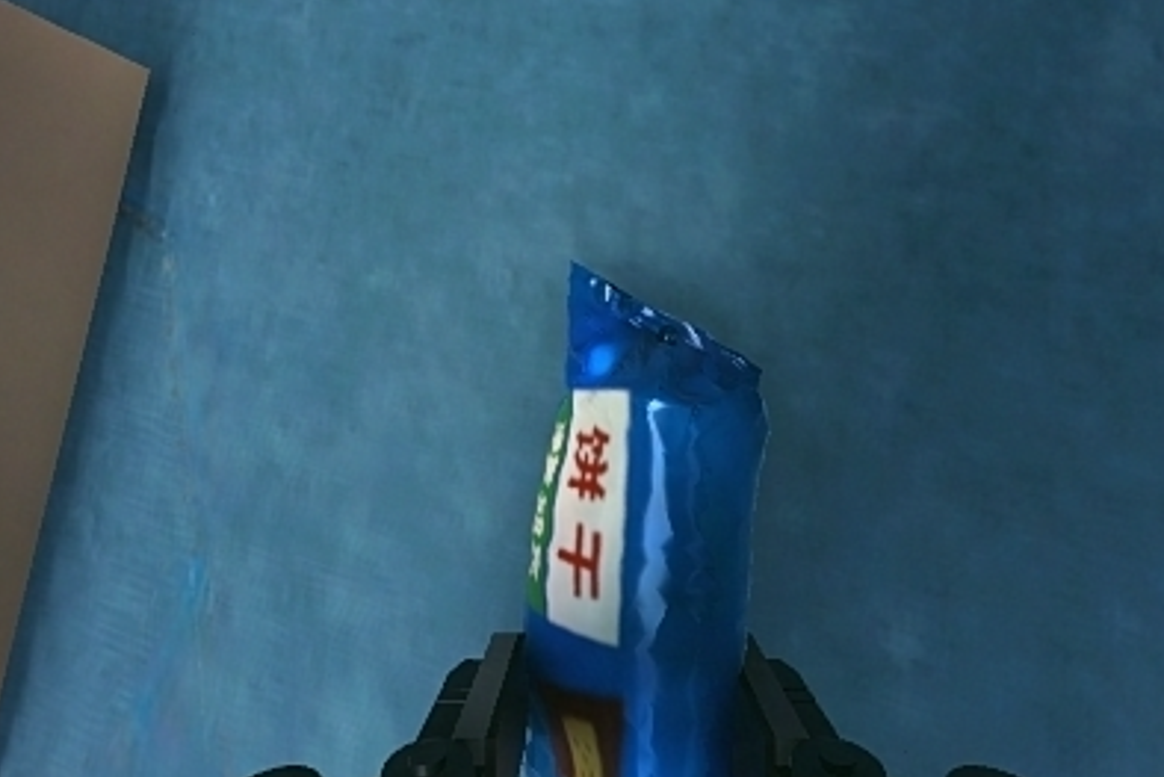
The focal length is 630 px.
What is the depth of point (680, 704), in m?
0.102
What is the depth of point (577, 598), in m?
0.109
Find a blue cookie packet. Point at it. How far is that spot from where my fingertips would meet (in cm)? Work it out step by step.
Where the fingertips would meet: at (622, 694), depth: about 12.3 cm
Blue cookie packet: at (663, 471), depth: about 10.3 cm
Ahead = object depth - fingertip depth = 10.3 - 12.3 = -2.0 cm
Right of the fingertips: about 0.6 cm
Down from the fingertips: about -4.8 cm
Distance = sqrt(ahead^2 + right^2 + down^2) = sqrt((-2.0)^2 + 0.6^2 + (-4.8)^2) = 5.2 cm
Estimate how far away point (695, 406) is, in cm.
10.4
